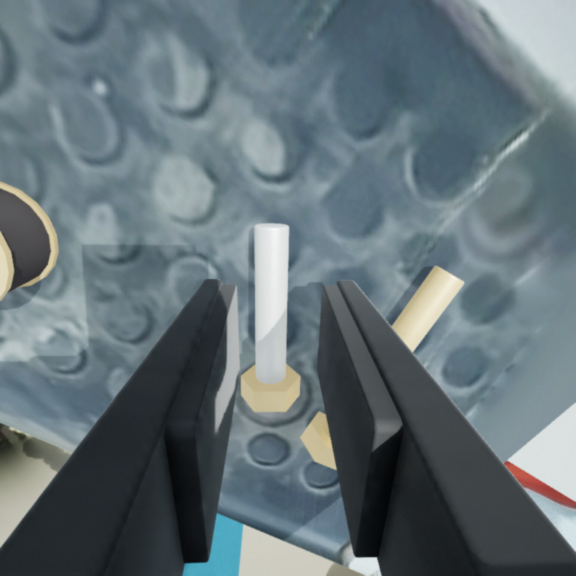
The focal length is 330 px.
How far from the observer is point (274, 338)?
0.081 metres

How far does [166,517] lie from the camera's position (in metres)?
0.034

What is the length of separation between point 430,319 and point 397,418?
0.053 meters

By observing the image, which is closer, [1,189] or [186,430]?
[186,430]

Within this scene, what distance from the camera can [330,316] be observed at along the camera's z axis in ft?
0.201

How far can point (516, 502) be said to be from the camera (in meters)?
0.026

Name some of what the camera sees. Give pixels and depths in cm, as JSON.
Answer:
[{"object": "long brass coloured bolt", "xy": [438, 299], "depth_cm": 8.0}]

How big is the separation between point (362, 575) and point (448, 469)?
172.4 cm

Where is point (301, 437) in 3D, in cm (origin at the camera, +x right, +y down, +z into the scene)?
(0.4, 4.3, 9.6)

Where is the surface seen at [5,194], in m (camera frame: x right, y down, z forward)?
(-0.062, -0.021, 0.073)

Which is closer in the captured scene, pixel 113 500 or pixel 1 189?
pixel 113 500

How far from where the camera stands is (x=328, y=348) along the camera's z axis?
0.063 meters

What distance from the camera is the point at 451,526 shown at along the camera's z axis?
2.5 cm

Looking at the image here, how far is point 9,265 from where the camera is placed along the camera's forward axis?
0.066 m

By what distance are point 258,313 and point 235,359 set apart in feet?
0.049

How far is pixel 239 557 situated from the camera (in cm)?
70.2

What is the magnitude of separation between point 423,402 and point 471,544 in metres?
0.014
